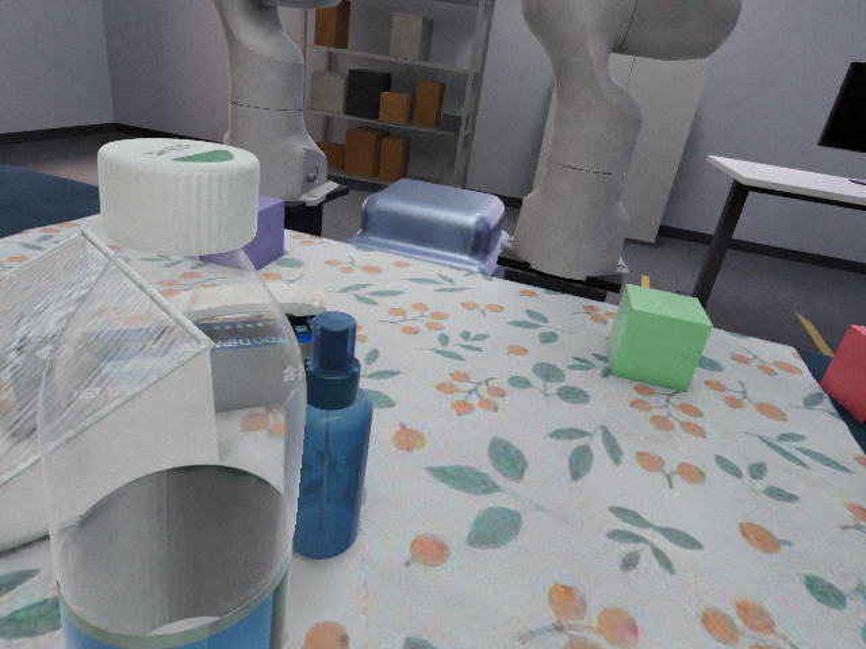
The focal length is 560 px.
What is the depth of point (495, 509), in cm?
35.3
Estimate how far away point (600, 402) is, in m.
0.487
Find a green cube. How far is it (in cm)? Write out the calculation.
Position in the image: (671, 325)
Endpoints: (611, 327), (703, 348)
Size in the image = sqrt((703 - 611)^2 + (348 - 327)^2) = 94 px
True size: about 9.1 cm
Distance from the camera = focal length * true size / size in the image = 560 * 9.1 / 94 = 54.2 cm
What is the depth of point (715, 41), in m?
0.651
